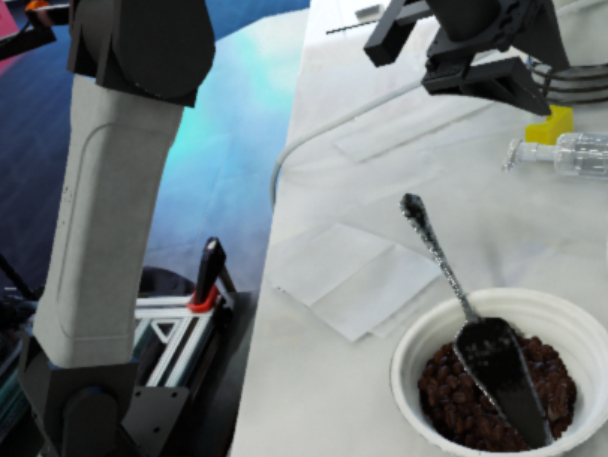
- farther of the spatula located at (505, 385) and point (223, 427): point (223, 427)
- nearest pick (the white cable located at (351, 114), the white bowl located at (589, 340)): the white bowl
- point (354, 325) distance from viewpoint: 55.7 centimeters
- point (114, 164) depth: 42.5 centimeters
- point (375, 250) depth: 63.8 centimeters
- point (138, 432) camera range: 57.3 centimeters
